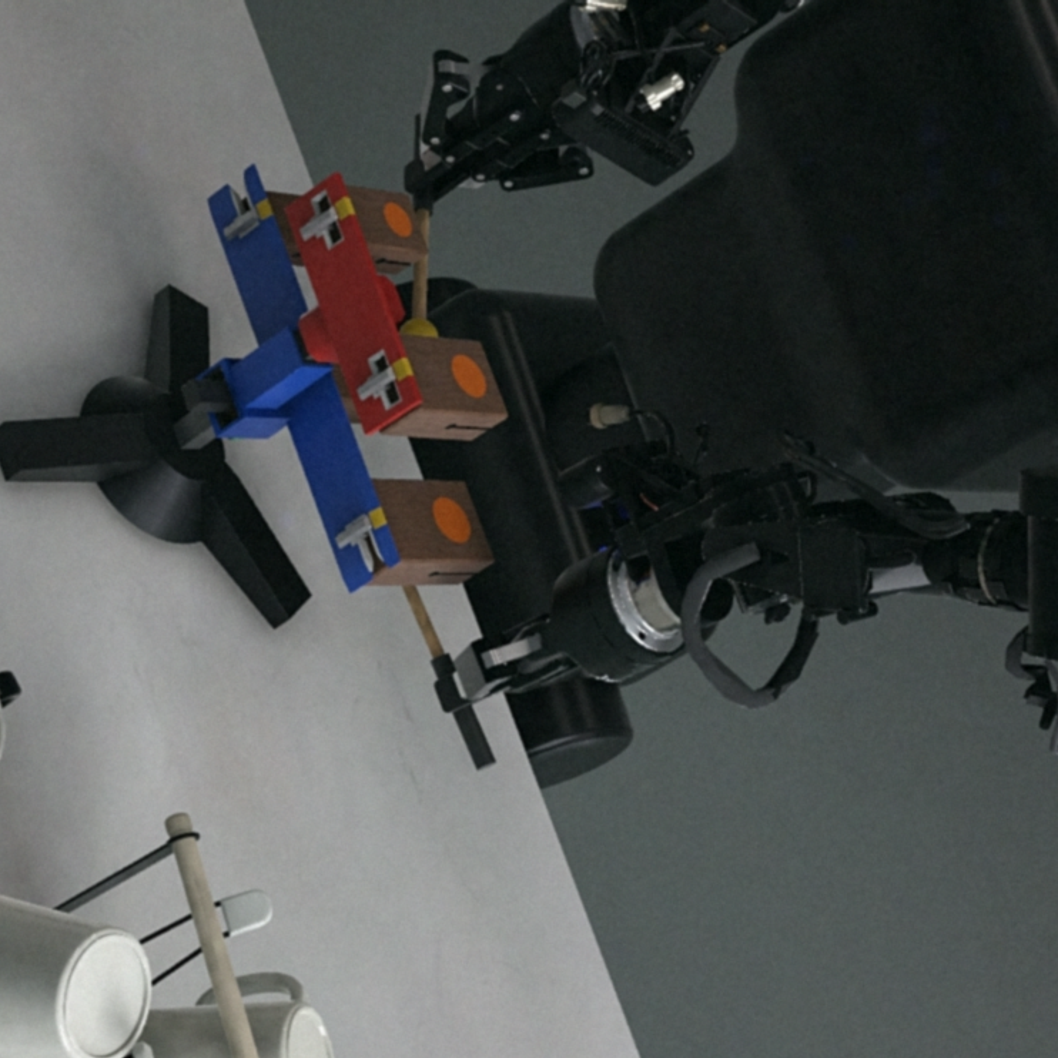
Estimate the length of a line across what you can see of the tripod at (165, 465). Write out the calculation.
True size ≈ 18.4 cm
Endpoints: (97, 383), (292, 617)
Apparent size = √((292 - 97)² + (617 - 383)²) = 305 px
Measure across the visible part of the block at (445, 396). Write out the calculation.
True size ≈ 6.0 cm
Endpoints: (441, 439), (451, 337)
Apparent size = √((451 - 441)² + (439 - 337)²) = 102 px
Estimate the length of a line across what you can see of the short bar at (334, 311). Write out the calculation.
True size ≈ 6.1 cm
Endpoints: (299, 329), (393, 283)
Apparent size = √((393 - 299)² + (329 - 283)²) = 105 px
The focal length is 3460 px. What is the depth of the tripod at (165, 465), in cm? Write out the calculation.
Distance from the camera = focal length × true size / apparent size = 3460 × 18.4 / 305 = 208.7 cm
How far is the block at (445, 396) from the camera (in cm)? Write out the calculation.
Distance from the camera = focal length × true size / apparent size = 3460 × 6.0 / 102 = 203.5 cm
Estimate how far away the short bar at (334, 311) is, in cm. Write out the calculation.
Distance from the camera = focal length × true size / apparent size = 3460 × 6.1 / 105 = 201.0 cm
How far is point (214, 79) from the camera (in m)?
2.342
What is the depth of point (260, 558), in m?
2.114
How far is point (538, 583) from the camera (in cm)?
229.4
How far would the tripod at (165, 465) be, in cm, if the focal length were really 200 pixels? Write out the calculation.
Distance from the camera = focal length × true size / apparent size = 200 × 18.4 / 305 = 12.1 cm
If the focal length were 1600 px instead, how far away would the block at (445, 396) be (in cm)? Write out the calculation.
Distance from the camera = focal length × true size / apparent size = 1600 × 6.0 / 102 = 94.1 cm
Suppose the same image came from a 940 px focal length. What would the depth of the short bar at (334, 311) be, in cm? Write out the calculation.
Distance from the camera = focal length × true size / apparent size = 940 × 6.1 / 105 = 54.6 cm
